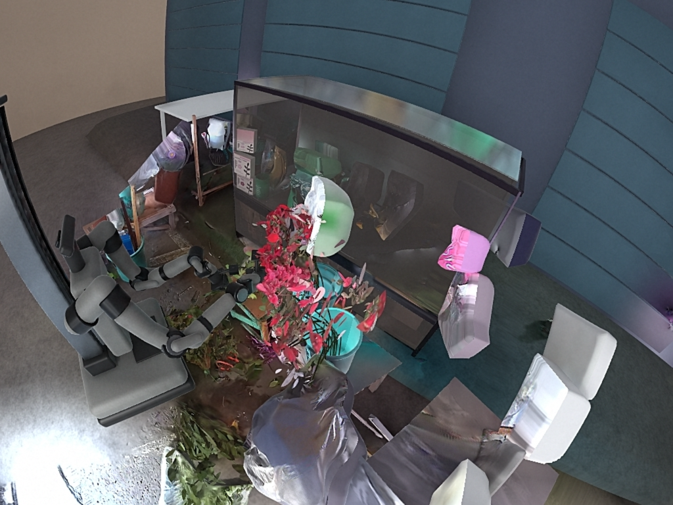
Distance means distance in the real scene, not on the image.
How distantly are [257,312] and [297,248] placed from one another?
507 mm

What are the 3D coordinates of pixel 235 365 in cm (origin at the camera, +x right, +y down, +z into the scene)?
(-46.3, 52.1, 122.4)

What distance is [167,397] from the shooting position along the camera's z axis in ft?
3.134

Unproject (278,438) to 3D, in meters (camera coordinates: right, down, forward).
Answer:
(-0.153, 0.487, 0.653)

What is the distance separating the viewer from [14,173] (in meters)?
0.389

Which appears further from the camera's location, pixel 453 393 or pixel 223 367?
pixel 223 367

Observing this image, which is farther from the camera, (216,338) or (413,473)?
(216,338)

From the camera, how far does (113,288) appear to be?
613 mm

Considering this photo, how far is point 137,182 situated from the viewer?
53.69 inches

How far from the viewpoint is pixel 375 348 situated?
1157 millimetres

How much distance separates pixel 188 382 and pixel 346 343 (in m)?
0.674

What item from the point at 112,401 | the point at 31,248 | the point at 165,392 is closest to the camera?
the point at 31,248

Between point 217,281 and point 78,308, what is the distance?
23.77 inches

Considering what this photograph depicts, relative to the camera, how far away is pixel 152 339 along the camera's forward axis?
2.284 feet

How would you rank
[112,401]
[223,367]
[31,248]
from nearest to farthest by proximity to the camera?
[31,248]
[112,401]
[223,367]

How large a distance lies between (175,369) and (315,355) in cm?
60.7

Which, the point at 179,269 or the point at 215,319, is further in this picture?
the point at 179,269

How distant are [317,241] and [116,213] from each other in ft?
4.723

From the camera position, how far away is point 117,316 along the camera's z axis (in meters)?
0.618

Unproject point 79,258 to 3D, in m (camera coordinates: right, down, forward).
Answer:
(-0.770, 0.017, 0.639)

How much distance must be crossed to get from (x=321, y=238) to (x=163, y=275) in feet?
2.273

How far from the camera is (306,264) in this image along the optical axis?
0.857 metres

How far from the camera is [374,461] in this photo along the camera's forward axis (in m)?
0.585
